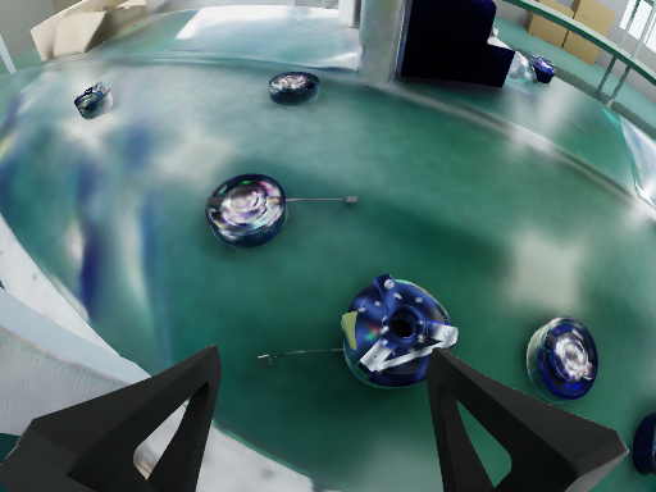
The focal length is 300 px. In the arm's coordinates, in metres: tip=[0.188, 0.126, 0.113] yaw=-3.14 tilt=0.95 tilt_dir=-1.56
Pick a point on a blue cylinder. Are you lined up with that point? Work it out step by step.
Blue cylinder: pixel (402, 345)
Where the gripper would land if lowered vertically: (323, 385)
Gap right in the image ≈ 0.040 m
Gap up in the image ≈ 0.016 m
Image right, in the arm's axes = (cos(yaw), sin(yaw)) = (cos(-3.14), sin(-3.14)) = (-1.000, -0.002)
Image up, in the arm's axes = (-sin(yaw), cos(yaw)) = (0.002, -1.000)
Move = gap right · image right + gap up · image up = 0.040 · (-1.000, -0.002) + 0.016 · (0.002, -1.000) = (-0.040, -0.016) m
New position = tip + move = (0.188, 0.126) + (-0.040, -0.016) = (0.148, 0.110) m
Length of the move = √((-0.040)² + (-0.016)²) = 0.043 m
Lined up (within 0.02 m)? 0.043 ≥ 0.02, so no
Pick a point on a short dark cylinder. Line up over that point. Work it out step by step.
Short dark cylinder: pixel (282, 94)
Where the gripper would land if lowered vertically: (323, 385)
Gap right in the image ≈ -0.062 m
Gap up in the image ≈ 0.303 m
Image right, in the arm's axes = (cos(yaw), sin(yaw)) = (cos(-3.14), sin(-3.14)) = (-1.000, -0.002)
Image up, in the arm's axes = (-sin(yaw), cos(yaw)) = (0.002, -1.000)
Move = gap right · image right + gap up · image up = -0.062 · (-1.000, -0.002) + 0.303 · (0.002, -1.000) = (0.063, -0.303) m
New position = tip + move = (0.188, 0.126) + (0.063, -0.303) = (0.251, -0.177) m
Length of the move = √(0.063² + (-0.303)²) = 0.309 m
Lined up before moving (within 0.02 m)? 0.309 ≥ 0.02, so no
